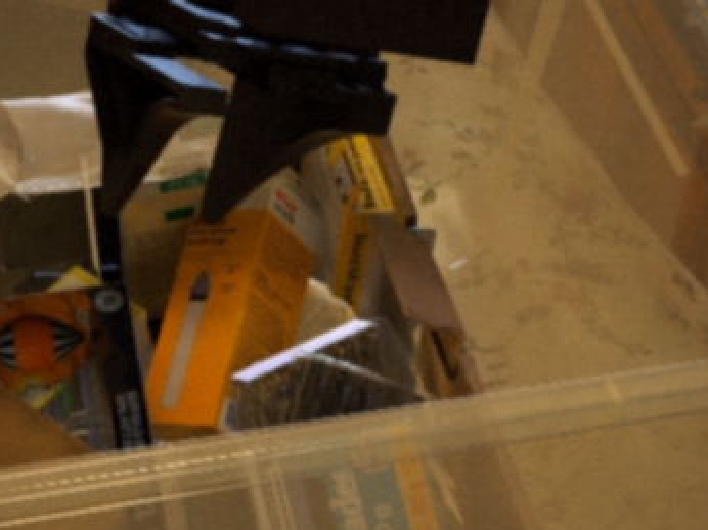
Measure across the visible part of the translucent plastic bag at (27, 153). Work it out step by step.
Actual size ≈ 4.3 cm
Endpoints: (18, 100), (34, 192)
Size in pixels = √((34 − 18)² + (192 − 100)²) = 93 px
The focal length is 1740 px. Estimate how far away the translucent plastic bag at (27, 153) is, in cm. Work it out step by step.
Distance = focal length × actual size / size in pixels = 1740 × 4.3 / 93 = 80.5 cm
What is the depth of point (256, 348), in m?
0.803
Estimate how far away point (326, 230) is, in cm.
85.0
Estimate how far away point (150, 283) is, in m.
0.874
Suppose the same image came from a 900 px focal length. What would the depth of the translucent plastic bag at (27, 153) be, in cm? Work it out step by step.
Distance = focal length × actual size / size in pixels = 900 × 4.3 / 93 = 41.6 cm
